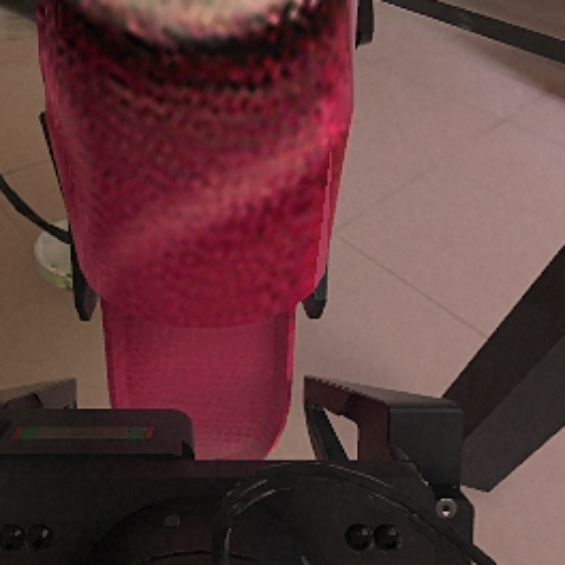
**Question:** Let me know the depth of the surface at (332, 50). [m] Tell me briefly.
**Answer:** The camera sees the surface at (332, 50) at a depth of 0.124m.

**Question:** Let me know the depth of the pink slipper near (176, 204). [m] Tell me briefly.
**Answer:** The camera sees the pink slipper near (176, 204) at a depth of 0.121m.

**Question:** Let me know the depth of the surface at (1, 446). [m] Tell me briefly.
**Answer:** The camera sees the surface at (1, 446) at a depth of 0.111m.

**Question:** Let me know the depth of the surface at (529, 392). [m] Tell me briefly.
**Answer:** The camera sees the surface at (529, 392) at a depth of 0.347m.

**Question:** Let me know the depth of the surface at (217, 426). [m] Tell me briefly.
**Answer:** The camera sees the surface at (217, 426) at a depth of 0.231m.

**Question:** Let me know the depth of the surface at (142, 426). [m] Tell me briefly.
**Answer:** The camera sees the surface at (142, 426) at a depth of 0.126m.

